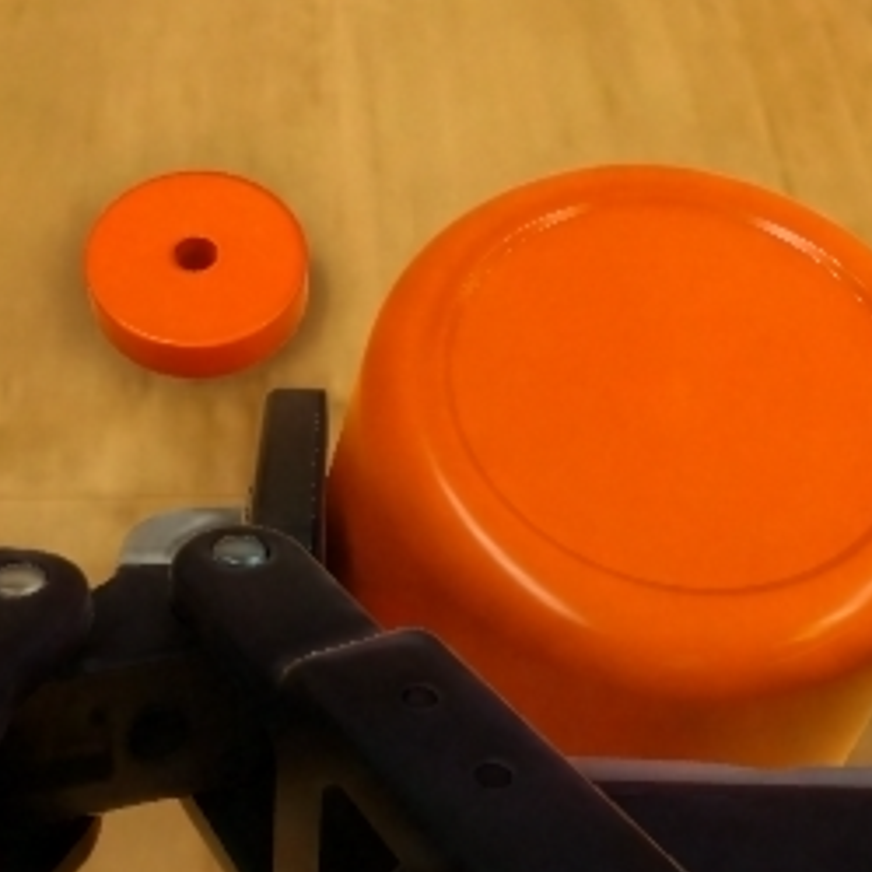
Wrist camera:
The range from the camera to the orange disc is 224 mm.
The real width of the orange disc is roughly 36 mm.
